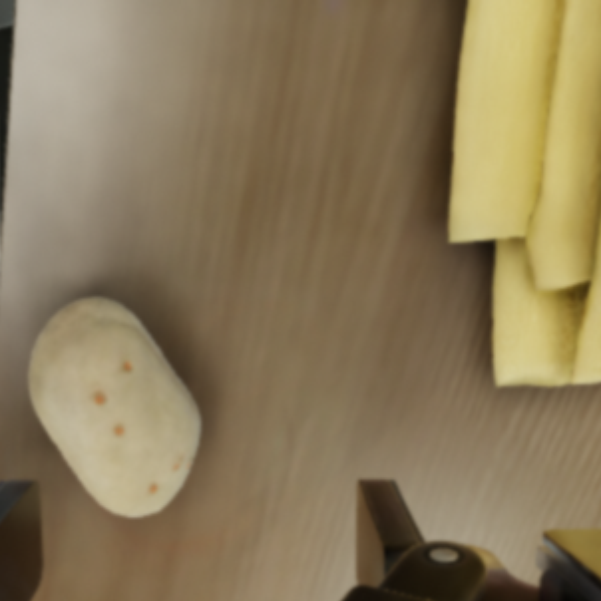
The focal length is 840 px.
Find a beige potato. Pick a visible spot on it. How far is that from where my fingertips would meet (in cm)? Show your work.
Where the fingertips would meet: pixel (200, 514), depth ≈ 17.3 cm
Beige potato: pixel (84, 355), depth ≈ 20.6 cm
Forward = object depth − fingertip depth = 20.6 − 17.3 = 3.3 cm
Right of the fingertips ≈ -3.1 cm
Down from the fingertips ≈ -3.3 cm
Distance = √(forward² + right² + down²) = √(3.3² + (-3.1)² + (-3.3)²) = 5.6 cm
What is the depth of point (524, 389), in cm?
24.2
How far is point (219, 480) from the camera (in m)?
0.255
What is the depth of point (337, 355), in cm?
23.7
